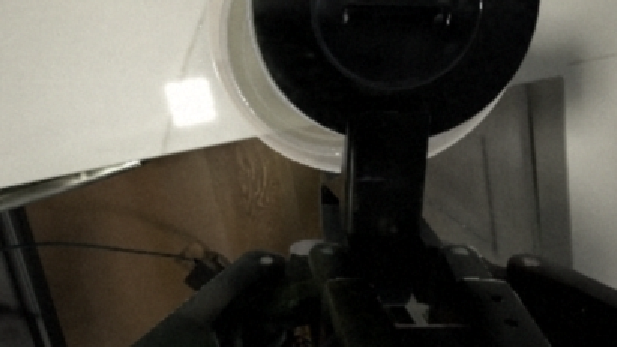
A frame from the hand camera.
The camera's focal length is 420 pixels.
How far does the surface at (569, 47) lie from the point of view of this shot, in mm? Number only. 263
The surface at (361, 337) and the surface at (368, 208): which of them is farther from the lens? surface at (368, 208)
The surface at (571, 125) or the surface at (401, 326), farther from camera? surface at (571, 125)
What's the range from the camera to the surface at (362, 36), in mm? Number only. 146
